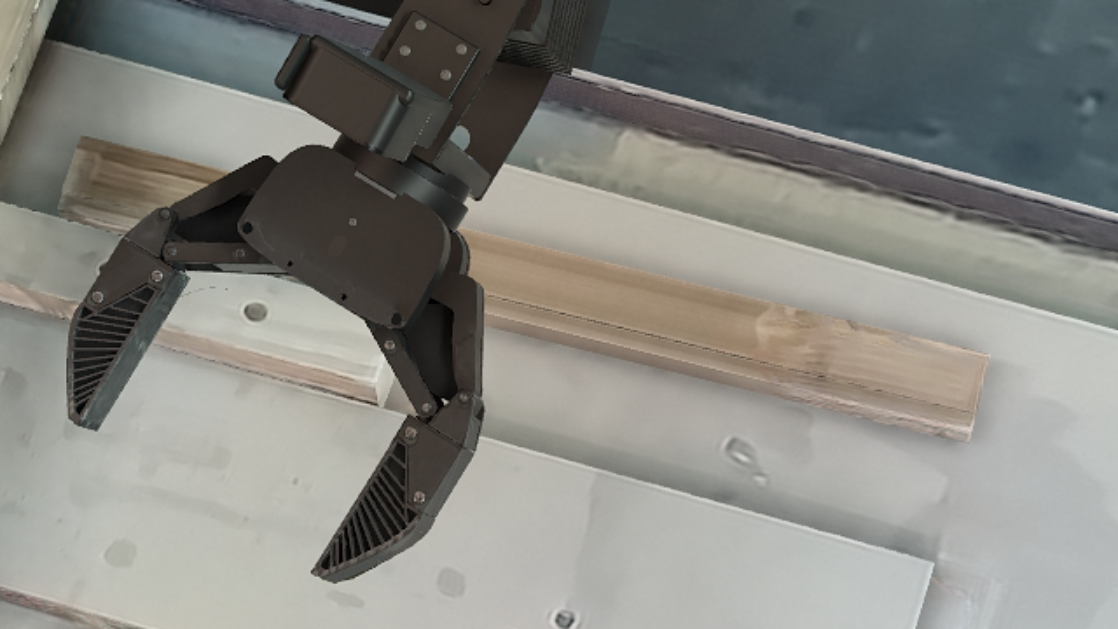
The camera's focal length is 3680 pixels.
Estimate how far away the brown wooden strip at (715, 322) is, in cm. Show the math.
True size ≈ 4.0 cm
Edge pixels: (702, 378), (724, 290)
Size in the image = √((724 − 702)² + (378 − 290)²) = 91 px
Depth = focal length × true size ÷ size in the image = 3680 × 4.0 ÷ 91 = 161.8 cm
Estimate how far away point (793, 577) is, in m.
1.577
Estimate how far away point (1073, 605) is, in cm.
158.8
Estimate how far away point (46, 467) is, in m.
1.600
